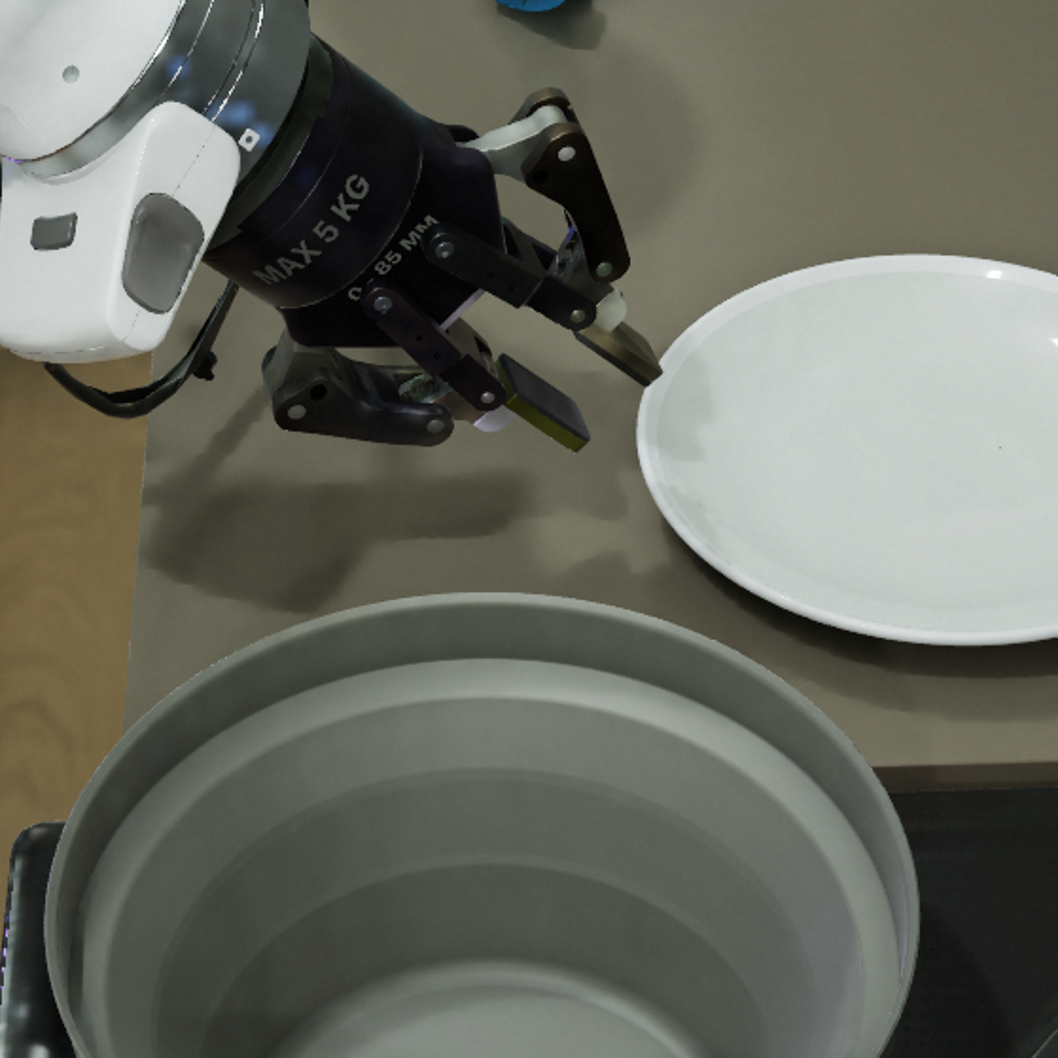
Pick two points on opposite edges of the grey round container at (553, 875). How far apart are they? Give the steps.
Actual size ≈ 22.1 cm
Edge pixels: (49, 875), (916, 875)
Size in pixels = 916 - 49 = 867 px
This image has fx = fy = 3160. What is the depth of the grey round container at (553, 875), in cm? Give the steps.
Distance from the camera = focal length · actual size / size in pixels = 3160 · 22.1 / 867 = 80.5 cm
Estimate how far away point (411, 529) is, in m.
1.080
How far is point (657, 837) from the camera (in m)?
0.871
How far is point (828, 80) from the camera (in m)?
1.278
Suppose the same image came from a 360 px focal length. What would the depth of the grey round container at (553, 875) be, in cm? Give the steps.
Distance from the camera = focal length · actual size / size in pixels = 360 · 22.1 / 867 = 9.2 cm
